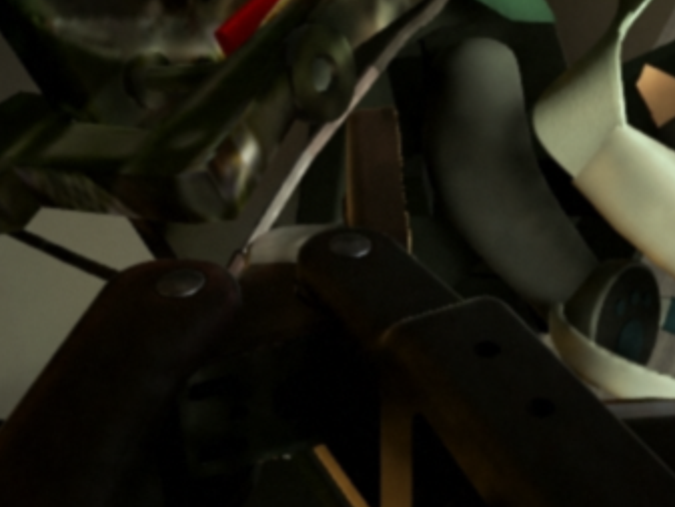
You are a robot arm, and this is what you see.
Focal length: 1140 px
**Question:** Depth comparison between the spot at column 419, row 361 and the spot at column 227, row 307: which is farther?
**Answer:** Depth comparison of the spot at column 419, row 361 and the spot at column 227, row 307: the farther is the spot at column 227, row 307.

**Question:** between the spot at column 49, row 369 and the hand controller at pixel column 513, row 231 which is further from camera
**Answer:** Between the spot at column 49, row 369 and the hand controller at pixel column 513, row 231, the more distant from the lens is the hand controller at pixel column 513, row 231.

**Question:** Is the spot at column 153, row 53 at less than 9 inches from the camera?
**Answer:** no

